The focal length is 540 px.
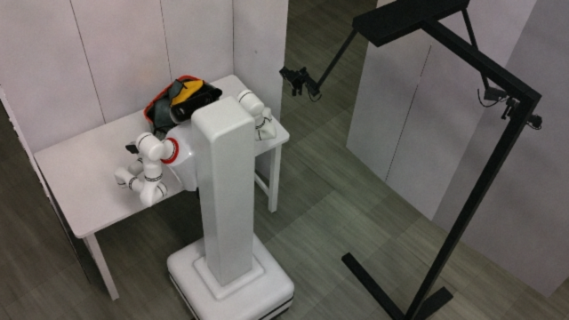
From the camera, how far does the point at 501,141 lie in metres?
1.843

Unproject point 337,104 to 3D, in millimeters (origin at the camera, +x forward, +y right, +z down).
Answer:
(4177, 411, -431)

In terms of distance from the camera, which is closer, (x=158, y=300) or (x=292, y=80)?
(x=292, y=80)

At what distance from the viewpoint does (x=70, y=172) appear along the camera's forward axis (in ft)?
8.816

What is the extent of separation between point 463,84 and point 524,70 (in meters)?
0.348

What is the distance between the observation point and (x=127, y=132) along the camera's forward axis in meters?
2.876

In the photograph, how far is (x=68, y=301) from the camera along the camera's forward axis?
3025mm

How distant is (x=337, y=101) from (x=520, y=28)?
193.9 cm

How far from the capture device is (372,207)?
3563mm

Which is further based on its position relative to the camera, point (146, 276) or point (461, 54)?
point (146, 276)

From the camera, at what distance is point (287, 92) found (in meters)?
4.229

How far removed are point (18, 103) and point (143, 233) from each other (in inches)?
45.70

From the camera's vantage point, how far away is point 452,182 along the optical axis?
3189mm

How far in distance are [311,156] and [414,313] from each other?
54.14 inches

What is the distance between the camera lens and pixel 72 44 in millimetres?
2472

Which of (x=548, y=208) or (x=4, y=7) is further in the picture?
(x=548, y=208)

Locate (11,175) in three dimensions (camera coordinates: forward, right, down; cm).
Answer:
(356.4, -181.1, 10.3)

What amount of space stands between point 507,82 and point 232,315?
1.720 metres

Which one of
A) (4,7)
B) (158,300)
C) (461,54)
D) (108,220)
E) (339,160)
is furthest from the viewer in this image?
(339,160)

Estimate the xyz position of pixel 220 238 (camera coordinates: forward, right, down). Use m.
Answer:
(2.397, -0.283, 0.350)

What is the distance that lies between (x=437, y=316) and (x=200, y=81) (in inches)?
74.13

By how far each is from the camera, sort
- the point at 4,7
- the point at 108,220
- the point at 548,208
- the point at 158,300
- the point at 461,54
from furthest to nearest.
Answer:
the point at 158,300
the point at 548,208
the point at 108,220
the point at 4,7
the point at 461,54

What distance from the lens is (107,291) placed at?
3.079 meters
